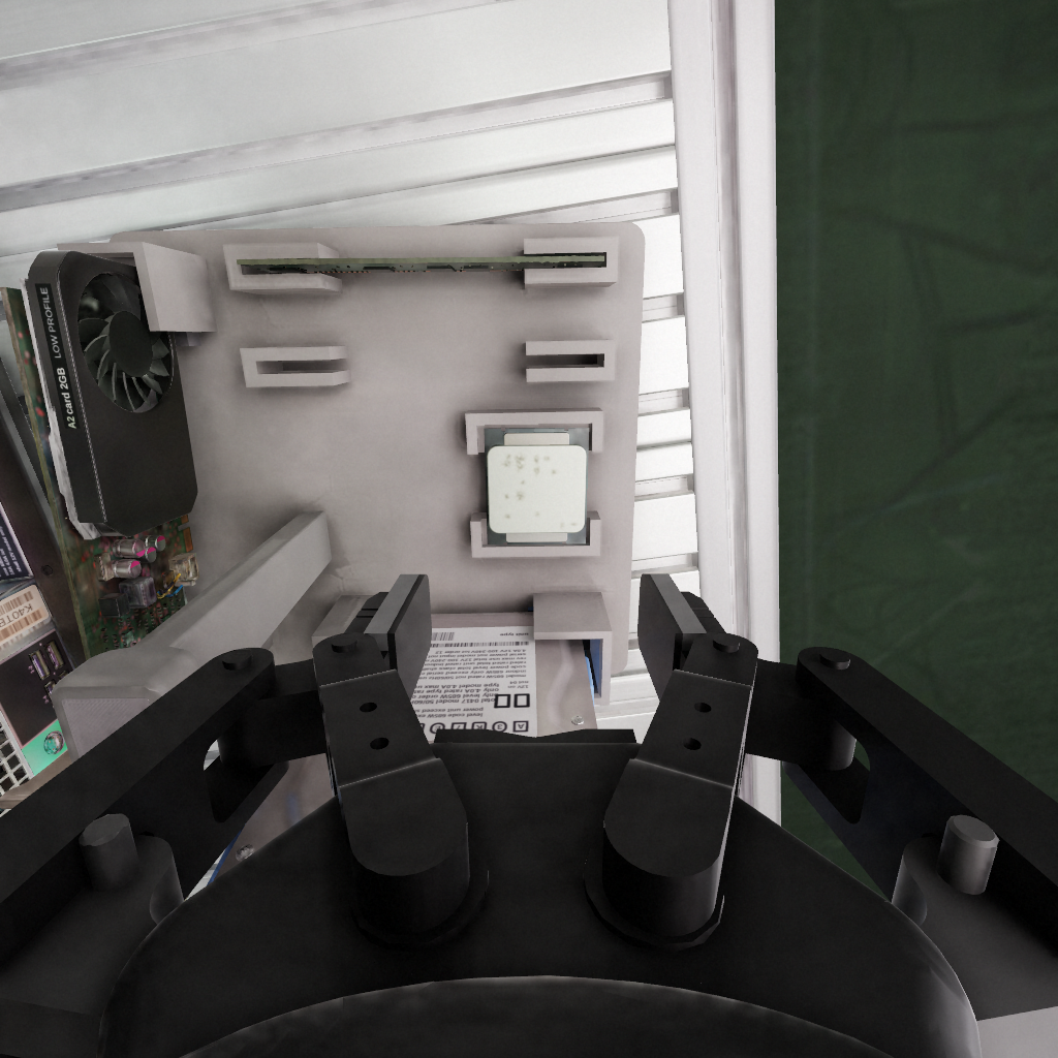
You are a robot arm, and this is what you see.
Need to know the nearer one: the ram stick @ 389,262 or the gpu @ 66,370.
The gpu.
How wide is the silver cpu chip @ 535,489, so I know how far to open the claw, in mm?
44 millimeters.
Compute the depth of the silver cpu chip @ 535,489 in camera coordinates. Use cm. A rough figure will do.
25 centimeters.
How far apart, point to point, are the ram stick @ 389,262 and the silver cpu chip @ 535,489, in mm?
104 millimeters.
